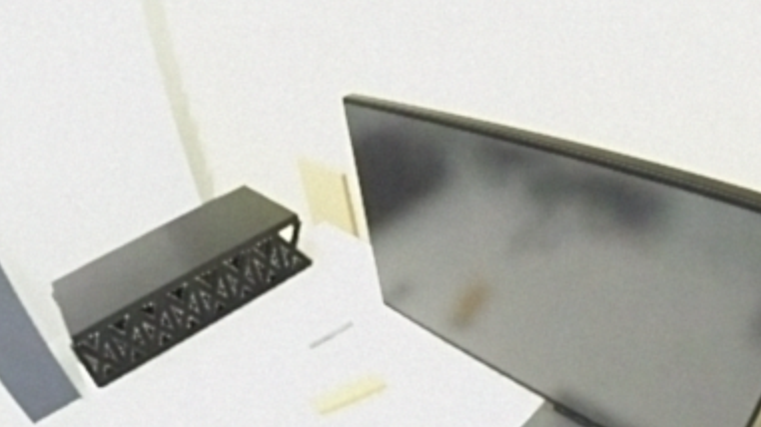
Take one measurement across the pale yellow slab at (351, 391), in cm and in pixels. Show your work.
Actual size ≈ 10.9 cm
Endpoints: (311, 408), (383, 379)
Size in the image = √((383 - 311)² + (408 - 379)²) = 78 px
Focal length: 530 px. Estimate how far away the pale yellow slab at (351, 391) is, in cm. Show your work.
Distance = focal length × actual size / size in the image = 530 × 10.9 / 78 = 74.1 cm
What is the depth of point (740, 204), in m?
0.32
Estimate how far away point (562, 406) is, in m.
0.56
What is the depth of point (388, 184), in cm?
64.4
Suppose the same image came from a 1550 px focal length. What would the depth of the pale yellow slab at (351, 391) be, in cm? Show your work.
Distance = focal length × actual size / size in the image = 1550 × 10.9 / 78 = 216.6 cm
